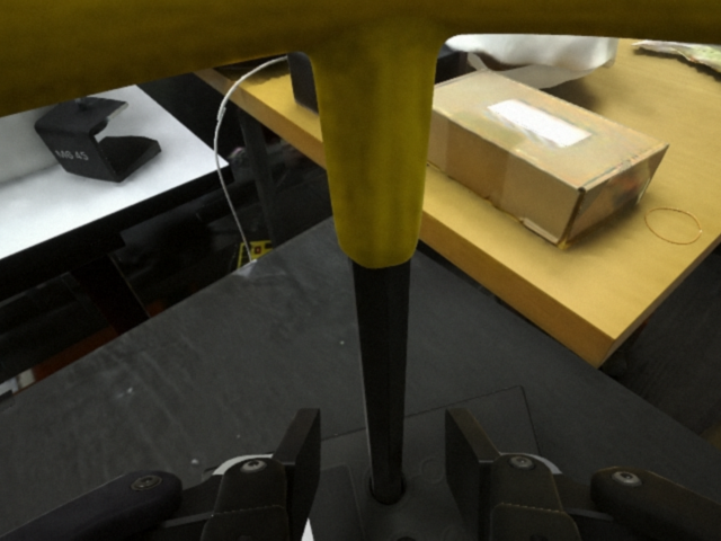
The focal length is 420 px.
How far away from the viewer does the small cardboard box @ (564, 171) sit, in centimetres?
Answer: The depth is 24.0 centimetres.
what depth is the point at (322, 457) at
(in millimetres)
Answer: Looks like 158 millimetres.
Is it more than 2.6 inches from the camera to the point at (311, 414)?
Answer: yes
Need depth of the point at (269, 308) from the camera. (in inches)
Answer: Estimated at 10.6 inches.
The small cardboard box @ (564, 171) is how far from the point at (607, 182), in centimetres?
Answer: About 2.5 centimetres apart.
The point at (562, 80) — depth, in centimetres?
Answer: About 39.0 centimetres.
